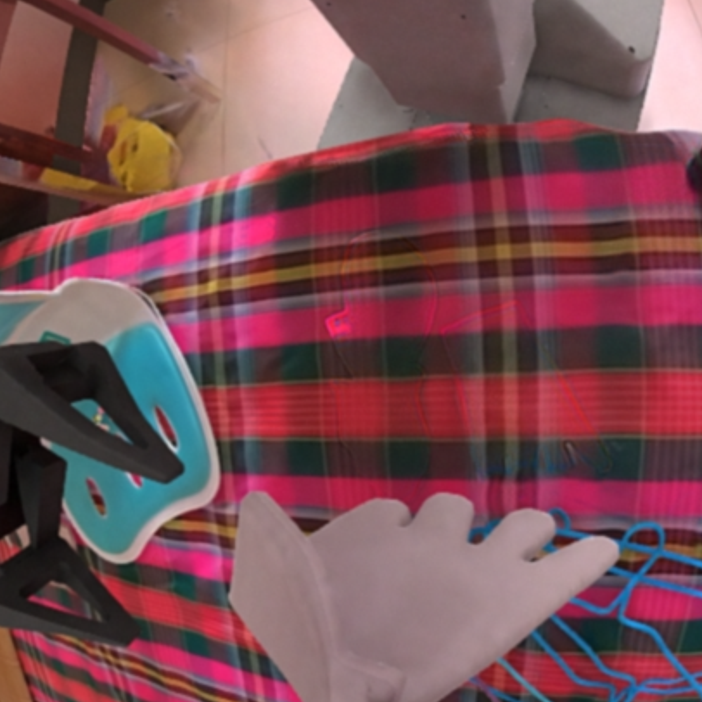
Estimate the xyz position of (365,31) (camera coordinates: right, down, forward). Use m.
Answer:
(0.013, -0.335, 0.439)

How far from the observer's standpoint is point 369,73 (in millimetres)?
770

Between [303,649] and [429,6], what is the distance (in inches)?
17.98

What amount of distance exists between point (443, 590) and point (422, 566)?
0.058ft

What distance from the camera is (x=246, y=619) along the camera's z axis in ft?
0.467

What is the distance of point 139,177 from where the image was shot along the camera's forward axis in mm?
1134

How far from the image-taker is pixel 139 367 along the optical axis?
57.1 cm

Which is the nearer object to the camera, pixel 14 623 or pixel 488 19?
pixel 14 623

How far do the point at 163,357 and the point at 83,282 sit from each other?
0.461 ft

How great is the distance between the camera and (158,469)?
162mm

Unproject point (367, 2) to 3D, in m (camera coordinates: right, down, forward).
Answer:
(0.013, -0.325, 0.377)

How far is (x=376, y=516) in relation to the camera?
219mm

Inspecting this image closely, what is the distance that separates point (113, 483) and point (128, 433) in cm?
50.9

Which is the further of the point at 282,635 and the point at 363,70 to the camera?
the point at 363,70

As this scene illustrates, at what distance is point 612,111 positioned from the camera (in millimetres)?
622

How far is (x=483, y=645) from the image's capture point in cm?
12.1

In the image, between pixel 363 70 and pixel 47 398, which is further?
pixel 363 70

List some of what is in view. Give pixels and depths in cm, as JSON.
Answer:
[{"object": "white glove", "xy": [403, 645], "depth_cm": 12.5}, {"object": "blue hanger", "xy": [623, 595], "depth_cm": 35.1}, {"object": "yellow bag", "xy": [151, 161], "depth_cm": 111.8}]
